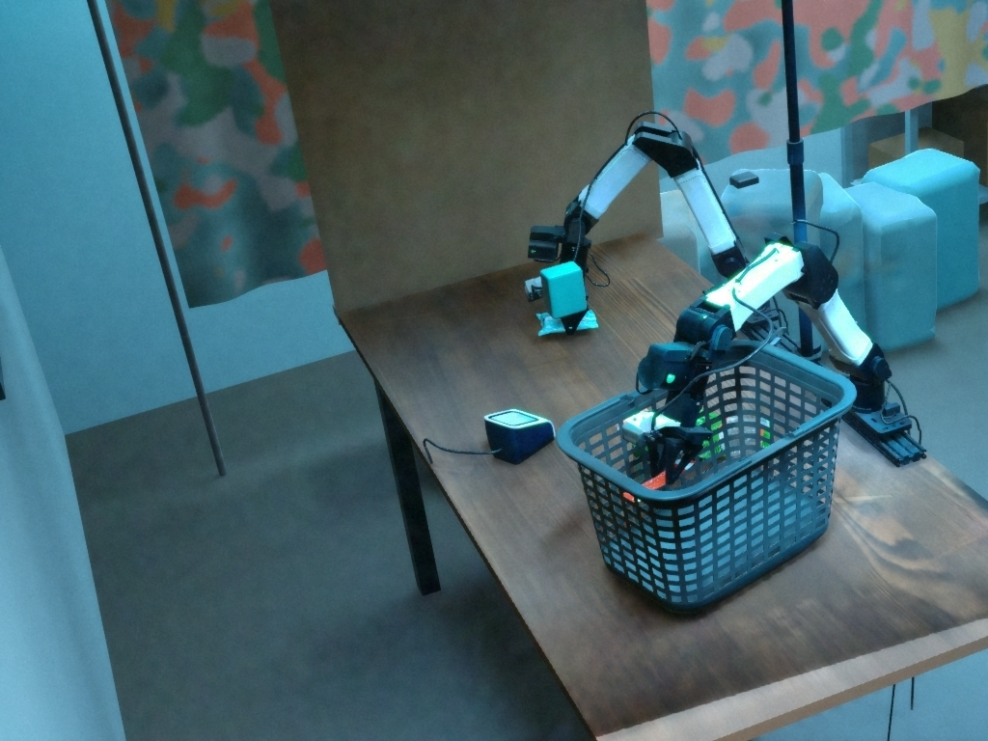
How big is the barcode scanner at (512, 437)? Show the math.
Real size: about 12.9 cm
Opposite edges: (489, 443), (553, 427)
Size in pixels = sqrt((553 - 489)^2 + (443 - 427)^2) = 66 px
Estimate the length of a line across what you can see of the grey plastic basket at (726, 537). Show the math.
Real size: about 41.7 cm
Opposite edges: (595, 528), (839, 431)
Size in pixels = sqrt((839 - 595)^2 + (528 - 431)^2) = 263 px
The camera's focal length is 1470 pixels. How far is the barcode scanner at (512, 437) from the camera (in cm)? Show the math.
Distance = focal length * real size / size in pixels = 1470 * 12.9 / 66 = 287.3 cm
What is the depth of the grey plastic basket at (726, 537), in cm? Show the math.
Distance = focal length * real size / size in pixels = 1470 * 41.7 / 263 = 233.1 cm
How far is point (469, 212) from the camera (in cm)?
347.2
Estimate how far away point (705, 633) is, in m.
2.302
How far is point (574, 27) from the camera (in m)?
3.334
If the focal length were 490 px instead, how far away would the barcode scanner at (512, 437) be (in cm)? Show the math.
Distance = focal length * real size / size in pixels = 490 * 12.9 / 66 = 95.8 cm
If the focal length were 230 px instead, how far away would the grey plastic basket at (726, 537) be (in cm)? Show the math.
Distance = focal length * real size / size in pixels = 230 * 41.7 / 263 = 36.5 cm
